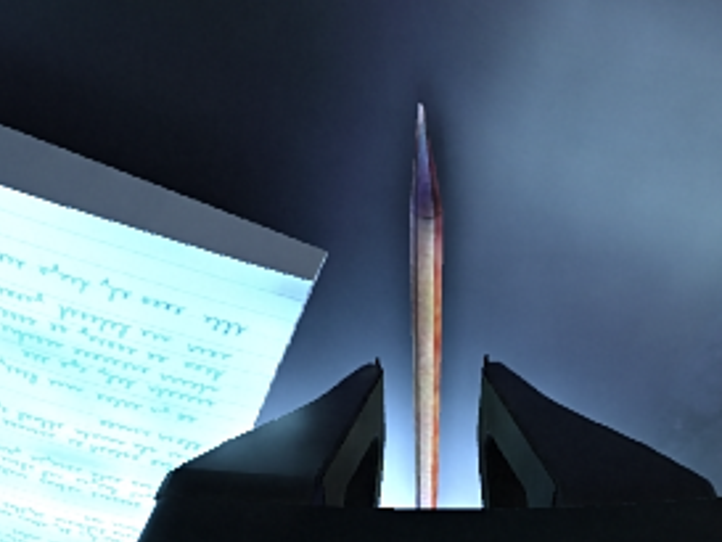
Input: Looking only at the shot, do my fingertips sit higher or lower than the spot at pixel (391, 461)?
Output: higher
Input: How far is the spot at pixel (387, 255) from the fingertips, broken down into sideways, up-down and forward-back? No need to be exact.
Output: 1 centimeter to the left; 2 centimeters up; 4 centimeters forward
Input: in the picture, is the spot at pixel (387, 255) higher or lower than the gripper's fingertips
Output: higher
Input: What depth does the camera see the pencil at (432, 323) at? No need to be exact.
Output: 18 centimeters
